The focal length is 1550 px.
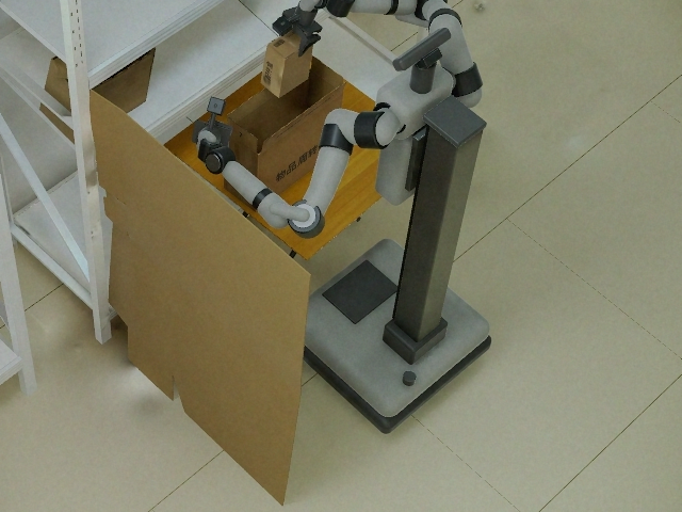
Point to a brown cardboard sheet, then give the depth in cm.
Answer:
(201, 293), 423.5 cm

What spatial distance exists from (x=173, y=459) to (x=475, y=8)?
219.9 centimetres

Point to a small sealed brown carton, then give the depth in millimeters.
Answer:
(275, 73), 4296 millimeters

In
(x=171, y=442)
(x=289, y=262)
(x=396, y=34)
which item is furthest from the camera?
(x=396, y=34)

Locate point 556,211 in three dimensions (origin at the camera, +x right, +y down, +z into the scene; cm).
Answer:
(74.4, -15.2, 535.7)

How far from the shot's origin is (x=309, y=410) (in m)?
4.84

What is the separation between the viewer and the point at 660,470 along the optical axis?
15.750 ft

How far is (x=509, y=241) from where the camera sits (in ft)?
17.29

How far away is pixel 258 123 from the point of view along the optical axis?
451.8 cm

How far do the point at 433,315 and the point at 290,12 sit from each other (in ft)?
3.30

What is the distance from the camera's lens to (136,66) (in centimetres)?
416.3

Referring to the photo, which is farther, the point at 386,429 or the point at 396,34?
the point at 396,34

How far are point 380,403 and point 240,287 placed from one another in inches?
32.47

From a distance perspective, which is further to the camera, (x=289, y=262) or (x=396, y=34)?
(x=396, y=34)

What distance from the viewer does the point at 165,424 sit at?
477.1cm

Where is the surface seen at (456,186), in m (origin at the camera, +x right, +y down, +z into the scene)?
(0.303, -0.183, 4.073)

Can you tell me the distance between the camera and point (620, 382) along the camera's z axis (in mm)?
4976

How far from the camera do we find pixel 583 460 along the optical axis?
4.80 meters

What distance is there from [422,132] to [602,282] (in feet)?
4.62
